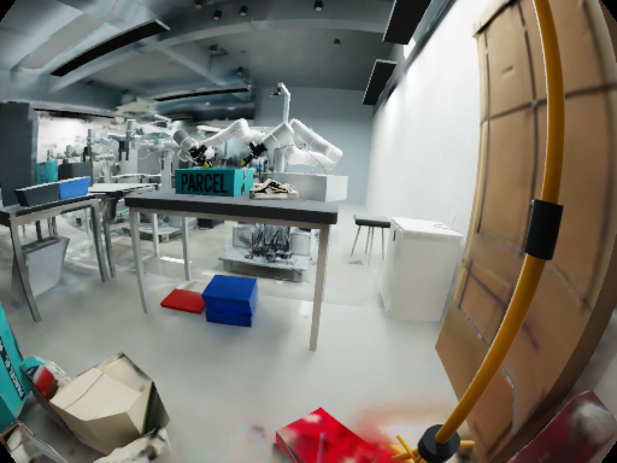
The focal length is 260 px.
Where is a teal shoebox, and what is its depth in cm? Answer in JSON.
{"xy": [235, 185], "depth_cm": 134.7}
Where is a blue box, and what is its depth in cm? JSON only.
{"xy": [234, 310], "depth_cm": 146.1}
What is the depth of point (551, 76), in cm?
19.8
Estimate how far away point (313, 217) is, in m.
1.087
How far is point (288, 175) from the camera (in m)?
1.464
